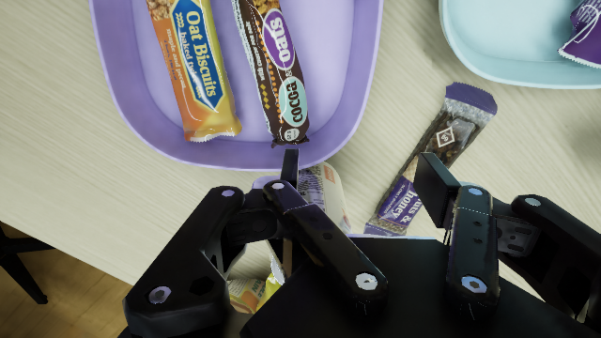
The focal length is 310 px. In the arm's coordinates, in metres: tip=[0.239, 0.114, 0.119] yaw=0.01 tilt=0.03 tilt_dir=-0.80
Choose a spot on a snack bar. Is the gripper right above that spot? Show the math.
Snack bar: pixel (258, 30)
Going straight down, the gripper lands at: (337, 112)
Error right in the picture ≈ -0.057 m
Error up in the picture ≈ 0.062 m
Picture right, in the arm's axes = (cos(yaw), sin(yaw)) = (cos(0.01), sin(0.01)) = (1.000, 0.010)
Picture up, in the arm's axes = (-sin(yaw), cos(yaw)) = (-0.010, 1.000)
Move = error right × picture right + error up × picture up = -0.057 × (1.000, 0.010) + 0.062 × (-0.010, 1.000) = (-0.058, 0.061) m
Goal = tip + move = (0.239, 0.114) + (-0.058, 0.061) = (0.181, 0.175) m
Length of the move = √((-0.058)² + 0.061²) = 0.084 m
Lined up (within 0.02 m)? 0.084 ≥ 0.02, so no
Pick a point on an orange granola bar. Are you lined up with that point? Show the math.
Orange granola bar: pixel (202, 57)
Going straight down, the gripper lands at: (337, 112)
Error right in the picture ≈ -0.097 m
Error up in the picture ≈ 0.044 m
Picture right, in the arm's axes = (cos(yaw), sin(yaw)) = (cos(0.01), sin(0.01)) = (1.000, 0.010)
Picture up, in the arm's axes = (-sin(yaw), cos(yaw)) = (-0.010, 1.000)
Move = error right × picture right + error up × picture up = -0.097 × (1.000, 0.010) + 0.044 × (-0.010, 1.000) = (-0.097, 0.043) m
Goal = tip + move = (0.239, 0.114) + (-0.097, 0.043) = (0.142, 0.157) m
Length of the move = √((-0.097)² + 0.043²) = 0.106 m
Lined up (within 0.02 m)? 0.106 ≥ 0.02, so no
